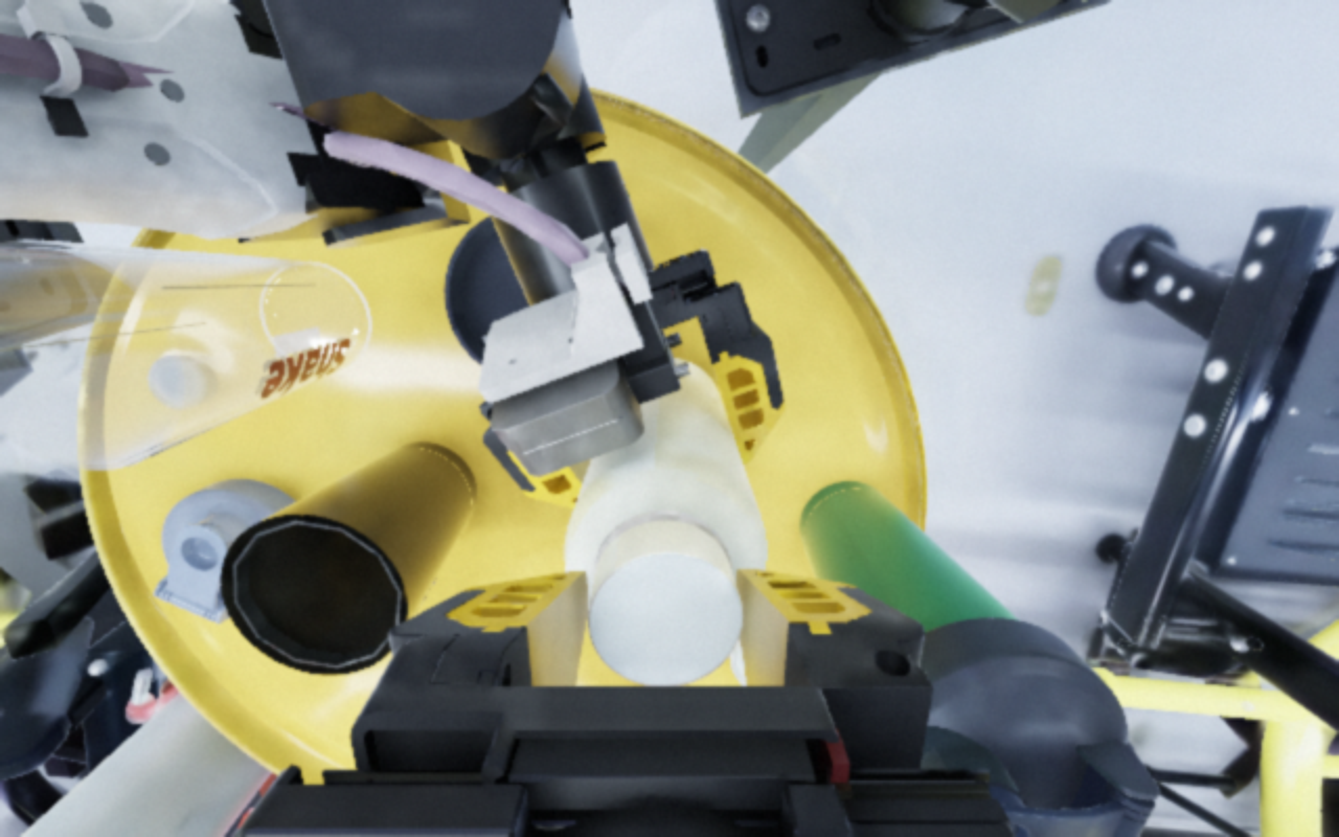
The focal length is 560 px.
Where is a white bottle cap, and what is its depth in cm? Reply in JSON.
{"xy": [662, 595], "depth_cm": 15.3}
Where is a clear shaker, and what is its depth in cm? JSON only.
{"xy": [224, 325], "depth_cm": 23.4}
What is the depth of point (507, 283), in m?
0.323
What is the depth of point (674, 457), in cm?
18.8
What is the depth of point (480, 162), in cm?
21.3
